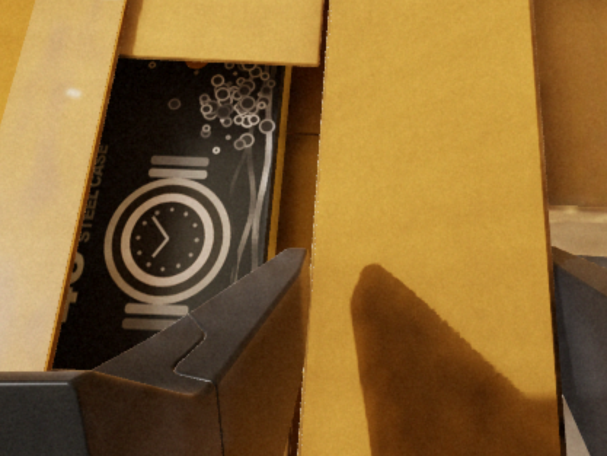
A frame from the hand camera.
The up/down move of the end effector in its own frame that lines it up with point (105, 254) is 2.2 centimeters down.
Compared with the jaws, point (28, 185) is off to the left.
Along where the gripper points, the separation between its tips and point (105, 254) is 5.3 centimeters.
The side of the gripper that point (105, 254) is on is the left.
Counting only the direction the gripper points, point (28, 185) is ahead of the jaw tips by 3.1 centimeters.
